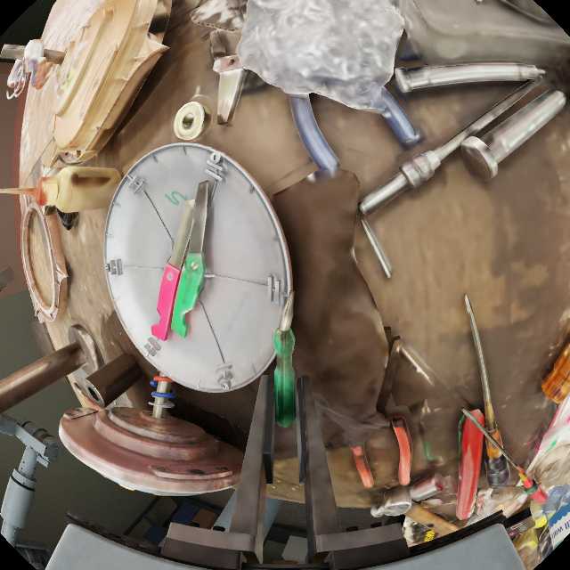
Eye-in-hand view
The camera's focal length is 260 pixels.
### what depth is the flanged steel pin at (x=527, y=120) at
The flanged steel pin at (x=527, y=120) sits 87 millimeters from the camera.

### depth of the round motor housing at (x=174, y=467)
The round motor housing at (x=174, y=467) lies at roughly 153 millimeters from the camera.

### what's the real distance the flanged steel pin at (x=527, y=120) to the green screwdriver at (x=284, y=361)
The distance from the flanged steel pin at (x=527, y=120) to the green screwdriver at (x=284, y=361) is 210 millimeters.

### Say the depth of the green screwdriver at (x=284, y=361).
Measured from the camera, the green screwdriver at (x=284, y=361) is 125 millimeters away.

### How far from the camera would you say the point at (x=297, y=15) is?
From the viewpoint of this photo, the point at (x=297, y=15) is 92 millimeters away.

### What's the distance to the curved blue tube at (x=322, y=159) from the camera position?
The camera is separated from the curved blue tube at (x=322, y=159) by 141 millimeters.

